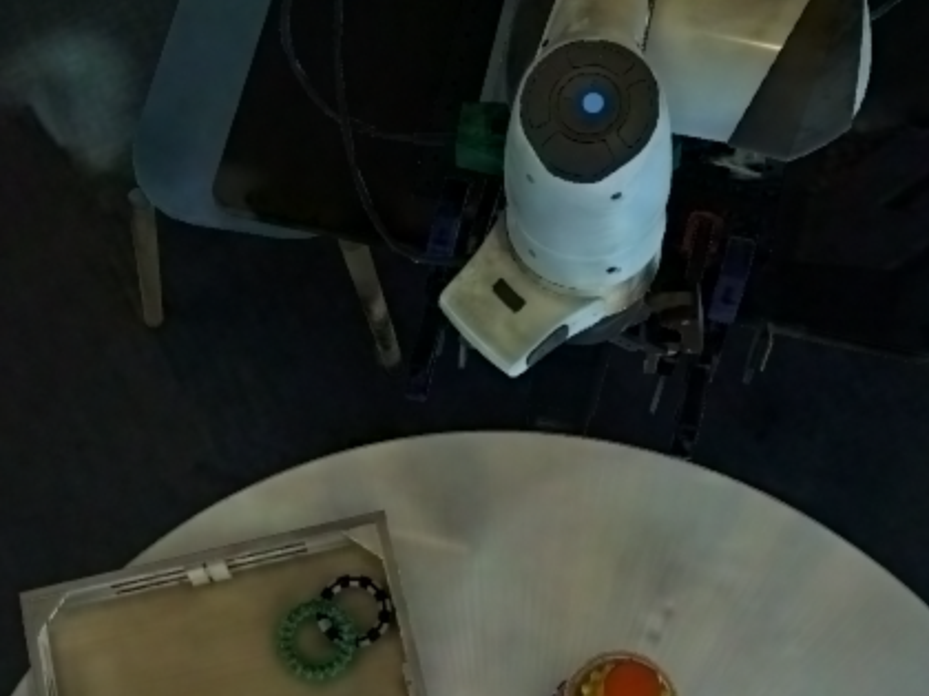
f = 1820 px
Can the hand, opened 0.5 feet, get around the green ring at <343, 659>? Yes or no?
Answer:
Yes
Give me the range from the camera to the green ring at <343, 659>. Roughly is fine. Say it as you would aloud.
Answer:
Five feet
